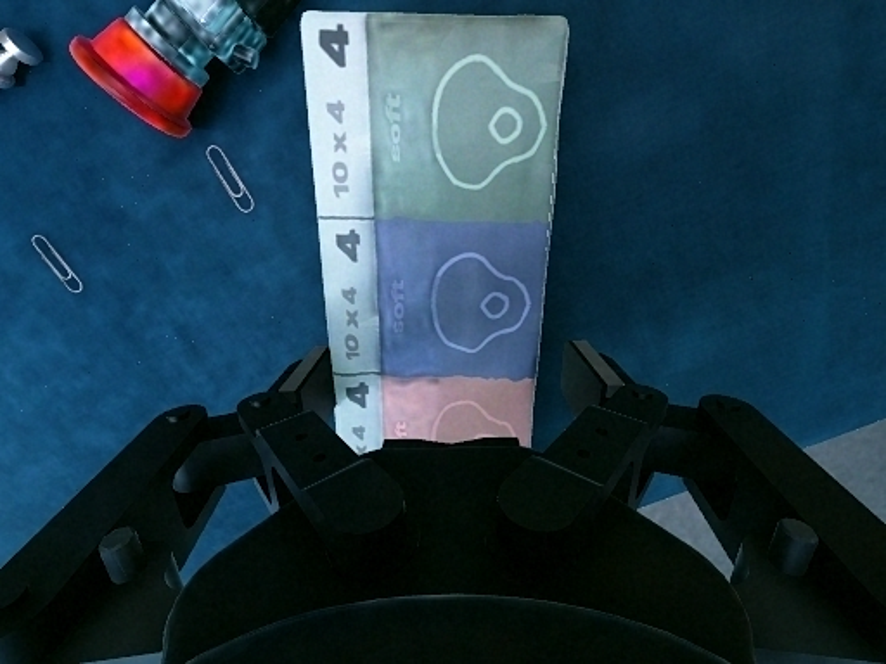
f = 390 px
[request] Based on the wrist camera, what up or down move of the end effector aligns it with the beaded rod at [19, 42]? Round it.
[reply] That's 11 cm up, gripper frame.
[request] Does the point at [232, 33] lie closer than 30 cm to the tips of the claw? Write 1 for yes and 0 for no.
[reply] 1
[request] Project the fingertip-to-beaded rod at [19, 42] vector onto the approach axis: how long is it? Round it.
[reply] 3 cm along the approach axis.
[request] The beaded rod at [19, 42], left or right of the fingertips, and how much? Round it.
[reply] About 16 cm to the left.
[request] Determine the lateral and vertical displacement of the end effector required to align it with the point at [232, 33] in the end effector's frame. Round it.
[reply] The sideways and vertical offset from the gripper's axis to the point at [232, 33] is 7 cm to the left and 11 cm up.
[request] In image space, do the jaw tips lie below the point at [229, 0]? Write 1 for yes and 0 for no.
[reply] 1.
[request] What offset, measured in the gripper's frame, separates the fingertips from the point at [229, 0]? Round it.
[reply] Shift 7 cm to the left, 12 cm up and 1 cm forward.
